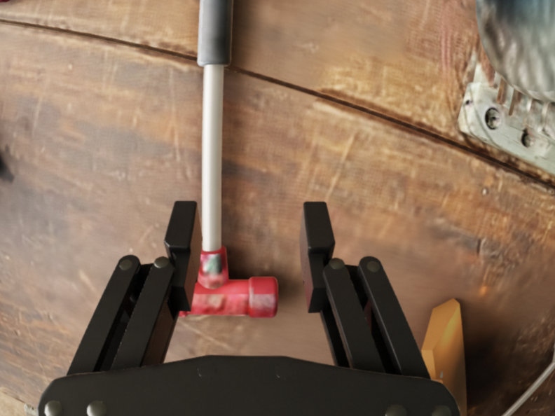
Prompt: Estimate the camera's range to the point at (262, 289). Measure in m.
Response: ~0.249 m

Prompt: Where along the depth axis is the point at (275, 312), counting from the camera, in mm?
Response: ~251 mm

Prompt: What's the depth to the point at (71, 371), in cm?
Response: ~6.8 cm

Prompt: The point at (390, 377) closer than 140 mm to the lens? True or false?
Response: true

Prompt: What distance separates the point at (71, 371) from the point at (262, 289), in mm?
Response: ~186 mm

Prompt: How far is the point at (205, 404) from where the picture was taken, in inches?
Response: ~2.5 in

